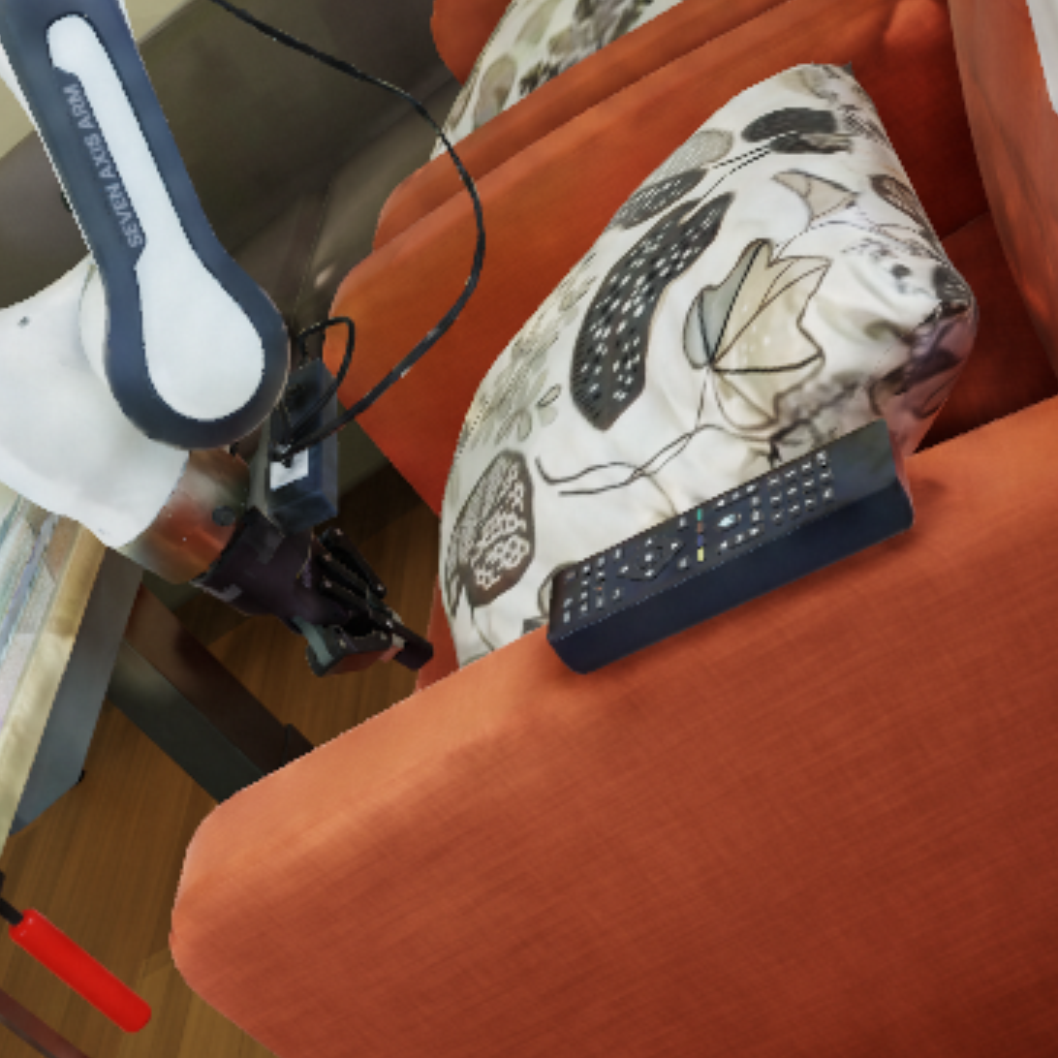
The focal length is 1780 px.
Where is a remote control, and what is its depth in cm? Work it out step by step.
Position in the image: (733, 544)
Endpoints: (546, 634), (906, 468)
Span in pixels = √((906 − 546)² + (634 − 468)²) = 396 px
Real span ≈ 16.4 cm
Depth = focal length × real span ÷ span in pixels = 1780 × 16.4 ÷ 396 = 73.7 cm
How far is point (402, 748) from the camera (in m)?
0.82
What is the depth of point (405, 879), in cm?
83.9
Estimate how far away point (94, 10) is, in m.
0.88
